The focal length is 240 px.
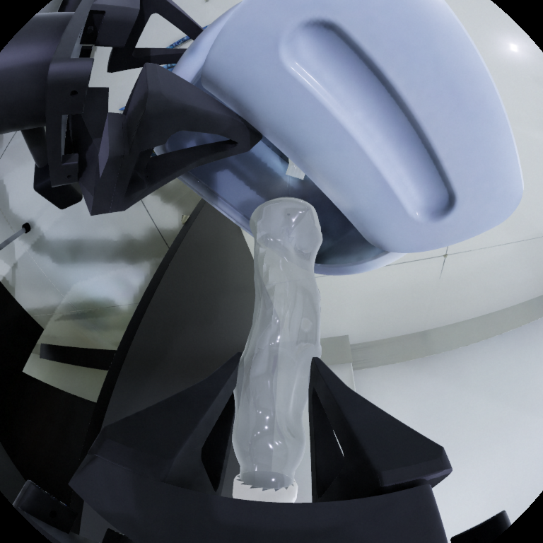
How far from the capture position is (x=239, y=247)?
0.42 m

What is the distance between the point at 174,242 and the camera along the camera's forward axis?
24.9 cm

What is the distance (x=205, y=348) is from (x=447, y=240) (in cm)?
24.8

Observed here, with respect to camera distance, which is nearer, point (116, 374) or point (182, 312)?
point (116, 374)

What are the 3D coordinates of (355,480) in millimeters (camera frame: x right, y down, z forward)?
(19, 47, 37)

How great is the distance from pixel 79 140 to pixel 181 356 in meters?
0.20

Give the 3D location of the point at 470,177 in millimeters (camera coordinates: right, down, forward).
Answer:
(71, -34, 60)

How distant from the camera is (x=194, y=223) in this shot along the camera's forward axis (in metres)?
0.28

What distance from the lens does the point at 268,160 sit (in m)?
0.30

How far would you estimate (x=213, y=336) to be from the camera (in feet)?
0.91

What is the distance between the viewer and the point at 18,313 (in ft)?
2.55

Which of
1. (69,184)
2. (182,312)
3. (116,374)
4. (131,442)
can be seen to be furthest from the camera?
(182,312)

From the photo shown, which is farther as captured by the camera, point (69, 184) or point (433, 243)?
point (69, 184)

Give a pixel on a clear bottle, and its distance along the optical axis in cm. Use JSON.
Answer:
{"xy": [269, 441], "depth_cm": 7.5}

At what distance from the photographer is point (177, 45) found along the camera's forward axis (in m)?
0.22

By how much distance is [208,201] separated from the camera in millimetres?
172

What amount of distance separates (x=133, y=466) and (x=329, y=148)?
10.4 centimetres

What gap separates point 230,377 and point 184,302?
0.568ft
